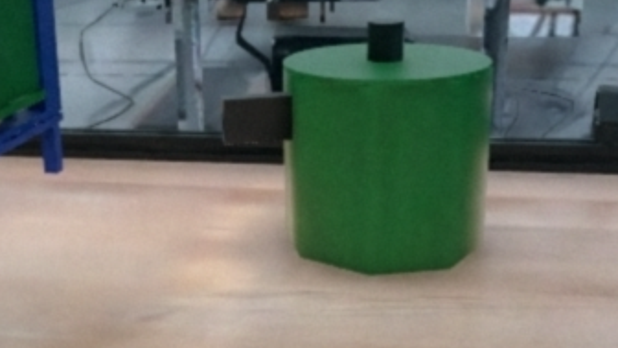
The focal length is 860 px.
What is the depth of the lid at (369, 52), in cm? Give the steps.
True size ≈ 9.6 cm
Edges: (298, 52), (479, 52)
Size in pixels = 479 − 298 = 181 px
Distance from the camera = focal length × true size / size in pixels = 860 × 9.6 / 181 = 45.6 cm
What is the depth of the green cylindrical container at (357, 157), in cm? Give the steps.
True size ≈ 9.5 cm
Edges: (356, 84), (360, 272)
Size in pixels = √((360 − 356)² + (272 − 84)²) = 188 px
Distance from the camera = focal length × true size / size in pixels = 860 × 9.5 / 188 = 43.5 cm
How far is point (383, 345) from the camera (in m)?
0.366
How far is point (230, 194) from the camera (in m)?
0.562
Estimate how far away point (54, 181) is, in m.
0.604
